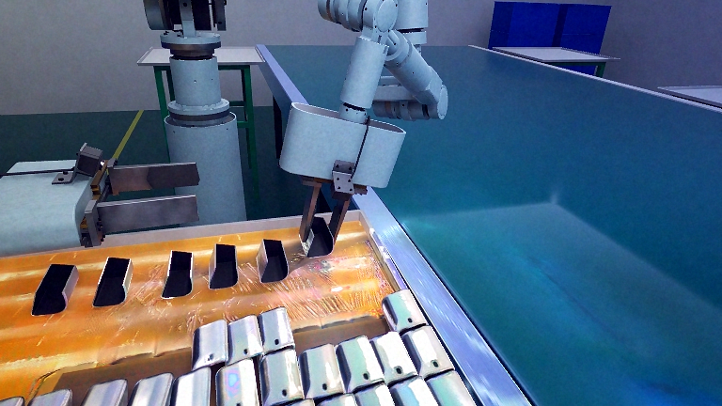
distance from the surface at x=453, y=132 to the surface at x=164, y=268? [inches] 37.1
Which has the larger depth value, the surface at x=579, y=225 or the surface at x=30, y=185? surface at x=579, y=225
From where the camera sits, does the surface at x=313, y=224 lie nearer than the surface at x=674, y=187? Yep.
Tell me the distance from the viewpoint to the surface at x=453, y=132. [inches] 52.5
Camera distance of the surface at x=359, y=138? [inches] 22.7
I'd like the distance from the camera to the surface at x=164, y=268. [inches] 25.5
